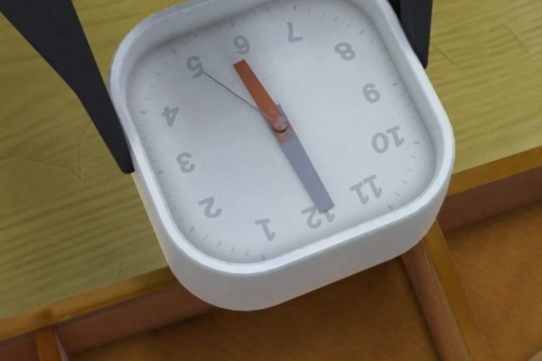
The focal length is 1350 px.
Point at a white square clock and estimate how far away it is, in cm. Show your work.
Position in the image: (290, 150)
Endpoints: (137, 190), (426, 74)
Size in the image = √((426 − 137)² + (190 − 74)²) = 311 px
Real size ≈ 8.8 cm
Depth = focal length × real size ÷ size in the image = 1350 × 8.8 ÷ 311 = 38.2 cm
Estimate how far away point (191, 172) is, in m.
0.38
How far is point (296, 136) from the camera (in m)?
0.39
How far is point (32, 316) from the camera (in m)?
0.43
